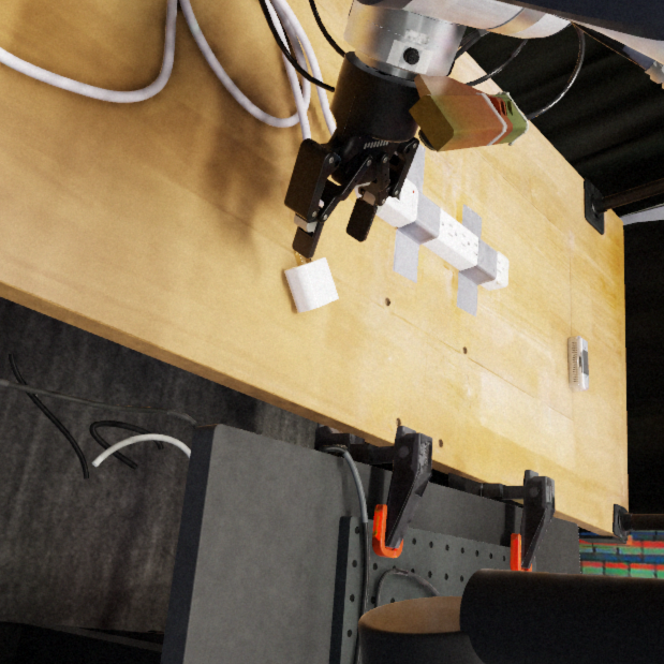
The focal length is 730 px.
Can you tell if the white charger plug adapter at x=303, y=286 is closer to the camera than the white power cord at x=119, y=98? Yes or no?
No.

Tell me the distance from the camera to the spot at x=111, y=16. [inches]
About 23.3 inches.

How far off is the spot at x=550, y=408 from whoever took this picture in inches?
About 42.0 inches.

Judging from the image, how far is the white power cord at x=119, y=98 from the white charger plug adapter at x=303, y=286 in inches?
About 8.9 inches.

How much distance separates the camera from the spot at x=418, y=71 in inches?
About 21.4 inches.

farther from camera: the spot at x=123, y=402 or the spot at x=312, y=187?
The spot at x=123, y=402.

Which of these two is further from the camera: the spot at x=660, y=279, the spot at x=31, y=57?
The spot at x=660, y=279.

